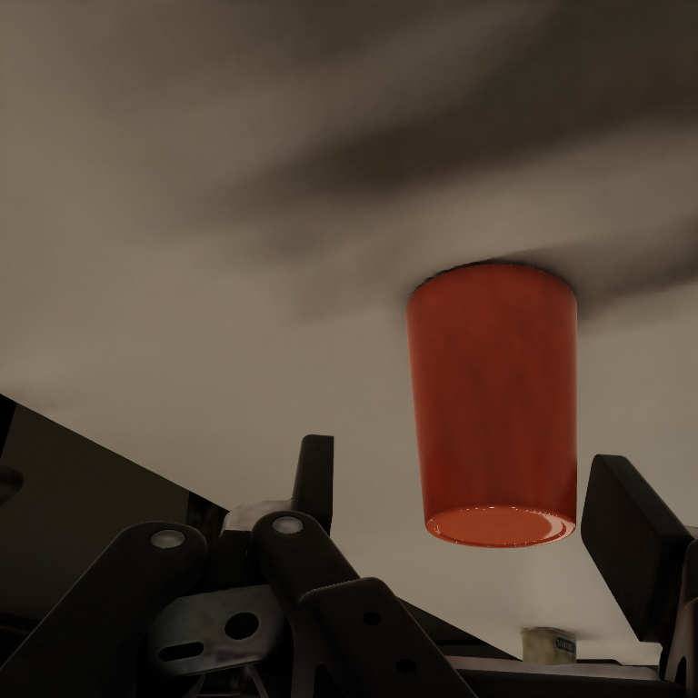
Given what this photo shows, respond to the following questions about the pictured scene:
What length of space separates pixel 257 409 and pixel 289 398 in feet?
0.047

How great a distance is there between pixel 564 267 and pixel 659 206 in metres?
0.025

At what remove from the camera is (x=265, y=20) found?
0.372ft

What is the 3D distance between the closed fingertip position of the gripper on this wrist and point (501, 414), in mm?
27

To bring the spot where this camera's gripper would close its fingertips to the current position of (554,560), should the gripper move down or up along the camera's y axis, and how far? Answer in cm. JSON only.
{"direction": "down", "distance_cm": 8.2}

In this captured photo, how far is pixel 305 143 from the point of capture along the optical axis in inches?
5.33

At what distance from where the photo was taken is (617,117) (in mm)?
126

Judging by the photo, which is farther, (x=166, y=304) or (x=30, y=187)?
(x=166, y=304)

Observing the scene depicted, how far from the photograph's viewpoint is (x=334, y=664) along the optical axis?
8.8 cm

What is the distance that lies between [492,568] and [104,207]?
32.4 centimetres

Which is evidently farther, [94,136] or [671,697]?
[94,136]

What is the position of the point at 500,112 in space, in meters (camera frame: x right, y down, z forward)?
(0.026, -0.040, 0.127)

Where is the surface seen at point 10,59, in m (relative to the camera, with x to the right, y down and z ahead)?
(-0.056, -0.048, 0.122)

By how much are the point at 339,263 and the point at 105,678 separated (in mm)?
102

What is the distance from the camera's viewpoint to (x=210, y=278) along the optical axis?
0.175 metres

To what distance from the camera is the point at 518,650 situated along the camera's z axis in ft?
2.221

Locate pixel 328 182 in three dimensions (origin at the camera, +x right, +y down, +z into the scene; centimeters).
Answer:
(-0.4, -3.2, 14.4)

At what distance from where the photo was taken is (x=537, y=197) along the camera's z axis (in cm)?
14.5

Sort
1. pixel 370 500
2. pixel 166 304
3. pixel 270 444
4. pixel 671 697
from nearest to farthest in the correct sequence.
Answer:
pixel 671 697 → pixel 166 304 → pixel 270 444 → pixel 370 500

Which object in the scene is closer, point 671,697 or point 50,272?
point 671,697

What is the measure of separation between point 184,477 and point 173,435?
0.045 metres

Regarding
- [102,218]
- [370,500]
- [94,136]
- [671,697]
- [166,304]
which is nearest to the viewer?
[671,697]

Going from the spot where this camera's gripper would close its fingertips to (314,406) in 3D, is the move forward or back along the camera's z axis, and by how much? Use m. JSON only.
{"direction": "forward", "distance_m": 0.065}

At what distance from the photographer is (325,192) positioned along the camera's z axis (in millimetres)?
147

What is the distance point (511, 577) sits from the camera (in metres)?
0.427

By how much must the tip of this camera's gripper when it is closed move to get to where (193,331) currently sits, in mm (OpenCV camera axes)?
(-66, -33, 27)

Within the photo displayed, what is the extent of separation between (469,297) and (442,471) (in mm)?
38
